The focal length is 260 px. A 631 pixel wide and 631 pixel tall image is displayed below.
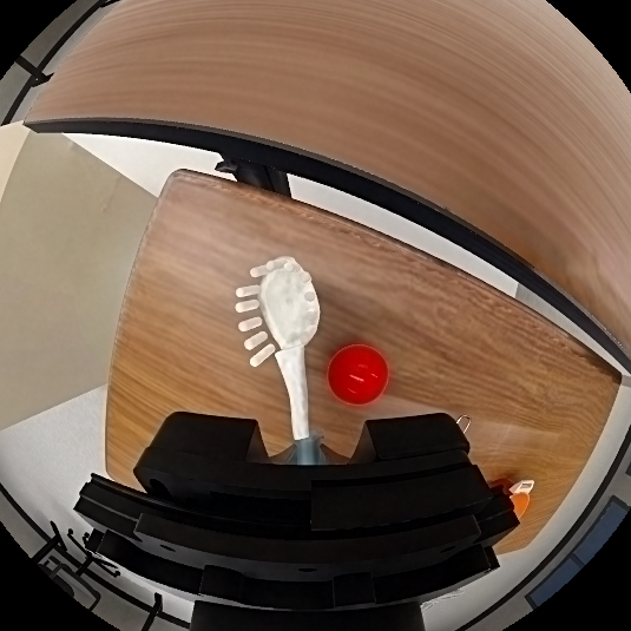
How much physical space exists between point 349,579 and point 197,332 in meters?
0.216

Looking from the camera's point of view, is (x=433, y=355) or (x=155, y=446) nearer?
(x=155, y=446)

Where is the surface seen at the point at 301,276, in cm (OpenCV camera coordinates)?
(-0.6, -1.8, 11.9)

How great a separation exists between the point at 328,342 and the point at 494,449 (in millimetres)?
236

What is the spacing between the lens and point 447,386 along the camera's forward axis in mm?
217

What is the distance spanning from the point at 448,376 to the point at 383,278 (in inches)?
4.32

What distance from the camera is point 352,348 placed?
0.185 meters

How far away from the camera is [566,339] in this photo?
217 millimetres

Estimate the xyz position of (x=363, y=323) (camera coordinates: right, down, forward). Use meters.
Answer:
(0.039, 0.007, 0.211)

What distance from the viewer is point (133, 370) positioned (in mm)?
213

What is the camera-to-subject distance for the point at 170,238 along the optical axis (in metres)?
0.203

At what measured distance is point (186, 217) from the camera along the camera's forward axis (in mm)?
202

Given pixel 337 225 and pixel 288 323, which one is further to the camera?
pixel 337 225

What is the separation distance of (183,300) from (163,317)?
0.027 meters

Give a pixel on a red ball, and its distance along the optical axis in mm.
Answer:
(361,372), 170 mm

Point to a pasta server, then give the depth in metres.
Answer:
[296,309], 0.138 metres

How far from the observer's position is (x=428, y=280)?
0.209 m

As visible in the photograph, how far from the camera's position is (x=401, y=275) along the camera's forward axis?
20.9 cm
